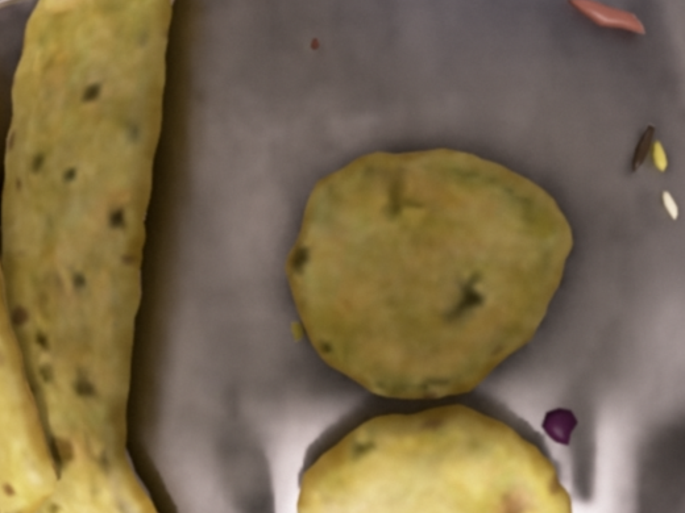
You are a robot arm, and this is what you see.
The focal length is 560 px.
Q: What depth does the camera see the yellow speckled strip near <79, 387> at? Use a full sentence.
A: From the lens, the yellow speckled strip near <79, 387> is about 5.4 in away.
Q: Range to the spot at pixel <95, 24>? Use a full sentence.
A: From the viewpoint of this photo, the spot at pixel <95, 24> is 5.3 in away.
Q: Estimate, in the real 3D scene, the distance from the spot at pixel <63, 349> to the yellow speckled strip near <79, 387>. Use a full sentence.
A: distance from the spot at pixel <63, 349> to the yellow speckled strip near <79, 387> is roughly 0.4 in
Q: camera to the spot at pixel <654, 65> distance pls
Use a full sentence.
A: From where the picture was taken, the spot at pixel <654, 65> is about 5.6 in away.
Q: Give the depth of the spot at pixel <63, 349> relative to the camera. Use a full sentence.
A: The spot at pixel <63, 349> lies at roughly 5.4 in from the camera.
